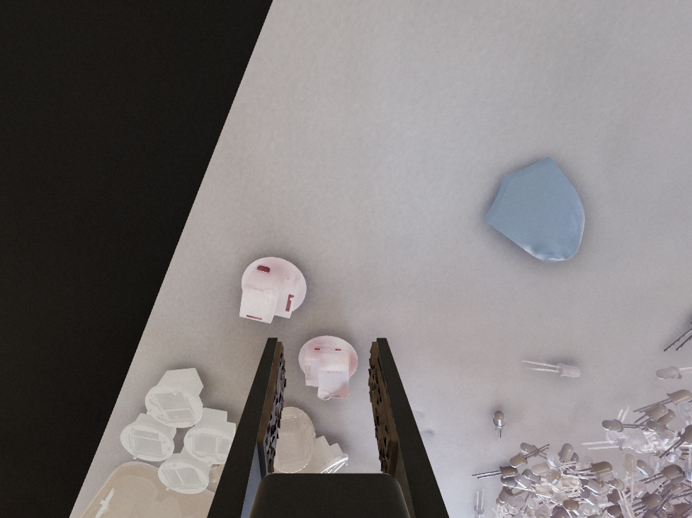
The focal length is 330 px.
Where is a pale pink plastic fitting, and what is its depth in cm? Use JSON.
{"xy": [321, 361], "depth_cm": 15.1}
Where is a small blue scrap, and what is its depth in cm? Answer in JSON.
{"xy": [547, 233], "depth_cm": 12.3}
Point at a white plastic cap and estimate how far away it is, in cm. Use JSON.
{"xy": [143, 433], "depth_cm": 18.1}
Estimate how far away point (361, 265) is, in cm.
14.5
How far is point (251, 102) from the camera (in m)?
0.121
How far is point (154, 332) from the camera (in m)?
0.169
